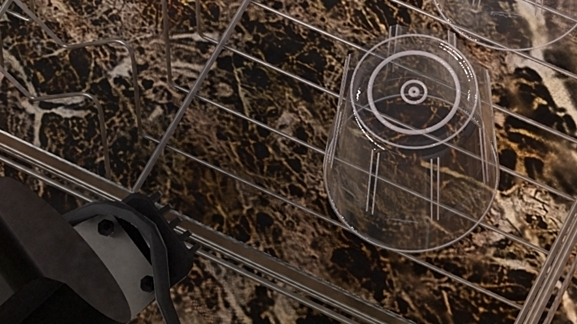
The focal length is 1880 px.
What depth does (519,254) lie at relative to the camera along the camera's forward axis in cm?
90.8

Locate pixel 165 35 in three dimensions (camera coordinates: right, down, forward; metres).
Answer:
(-0.058, -0.060, 0.895)

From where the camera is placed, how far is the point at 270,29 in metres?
0.964

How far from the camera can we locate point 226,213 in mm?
924

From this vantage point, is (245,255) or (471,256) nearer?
(245,255)

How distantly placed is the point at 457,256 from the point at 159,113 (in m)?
0.167

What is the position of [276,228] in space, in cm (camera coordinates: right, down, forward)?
(-0.6, 3.3, 92.0)

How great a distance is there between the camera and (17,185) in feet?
1.829

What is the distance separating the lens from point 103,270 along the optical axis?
22.37 inches

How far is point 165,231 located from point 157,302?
3.0cm

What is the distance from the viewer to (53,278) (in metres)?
0.515

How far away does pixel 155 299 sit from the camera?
636 millimetres

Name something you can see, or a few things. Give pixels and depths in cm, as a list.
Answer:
- metal wire dish rack (37, 153): 82.2 cm

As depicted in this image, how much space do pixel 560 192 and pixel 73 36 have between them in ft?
0.863

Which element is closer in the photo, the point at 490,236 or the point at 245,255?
the point at 245,255

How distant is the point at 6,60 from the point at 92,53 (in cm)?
4.4

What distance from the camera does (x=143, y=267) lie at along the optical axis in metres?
0.641

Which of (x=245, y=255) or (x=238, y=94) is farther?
(x=238, y=94)
